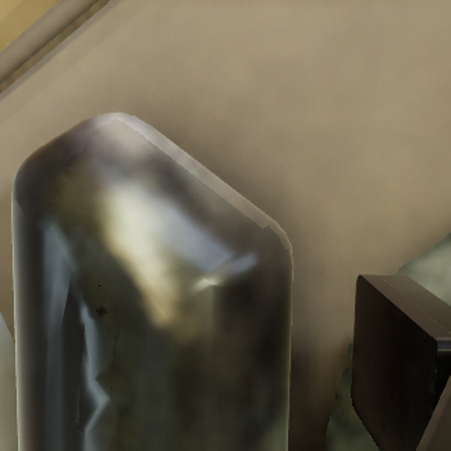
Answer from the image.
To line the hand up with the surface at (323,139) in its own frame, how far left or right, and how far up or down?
3.2 centimeters to the right and 3.0 centimeters up.
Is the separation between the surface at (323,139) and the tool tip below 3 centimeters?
No.
